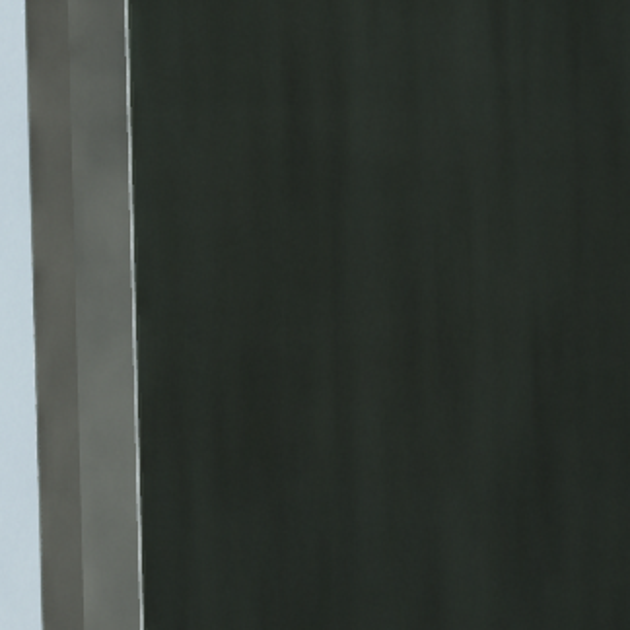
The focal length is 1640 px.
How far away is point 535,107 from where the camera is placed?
0.176 m

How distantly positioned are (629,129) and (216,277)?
4.7 centimetres

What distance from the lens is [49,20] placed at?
40.1 cm

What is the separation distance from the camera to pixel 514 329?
0.576 ft

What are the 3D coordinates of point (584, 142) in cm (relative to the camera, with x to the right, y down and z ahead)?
(2.9, -1.8, 17.7)

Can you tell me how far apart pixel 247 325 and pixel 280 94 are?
0.081ft

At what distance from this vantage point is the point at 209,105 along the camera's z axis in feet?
0.572

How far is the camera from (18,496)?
5.679ft

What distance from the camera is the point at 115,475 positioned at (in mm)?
407

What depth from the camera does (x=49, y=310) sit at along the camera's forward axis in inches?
15.70

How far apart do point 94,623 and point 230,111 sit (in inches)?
9.82

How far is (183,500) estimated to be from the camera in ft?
0.567

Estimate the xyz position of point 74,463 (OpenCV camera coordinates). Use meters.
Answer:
(-0.058, 0.036, 0.398)

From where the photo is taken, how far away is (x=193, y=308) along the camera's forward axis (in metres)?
0.174

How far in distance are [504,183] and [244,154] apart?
28 millimetres

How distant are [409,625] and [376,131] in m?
0.053

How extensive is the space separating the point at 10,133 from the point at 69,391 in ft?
4.542

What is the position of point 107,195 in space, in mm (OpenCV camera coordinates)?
(-51, -29, 409)
